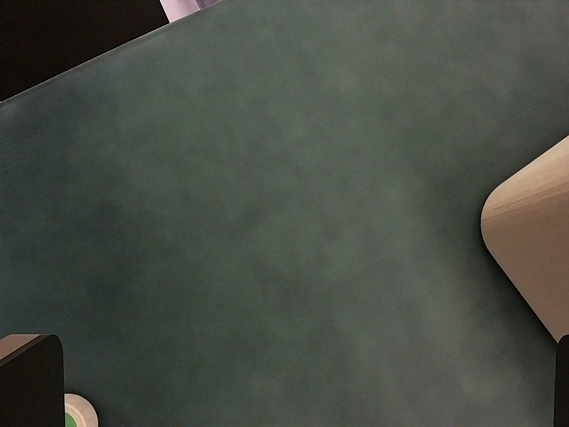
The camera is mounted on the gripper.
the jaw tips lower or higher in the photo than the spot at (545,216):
Lower
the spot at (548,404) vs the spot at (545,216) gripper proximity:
The spot at (545,216)
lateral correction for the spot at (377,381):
Right
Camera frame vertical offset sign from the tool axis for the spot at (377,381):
Down
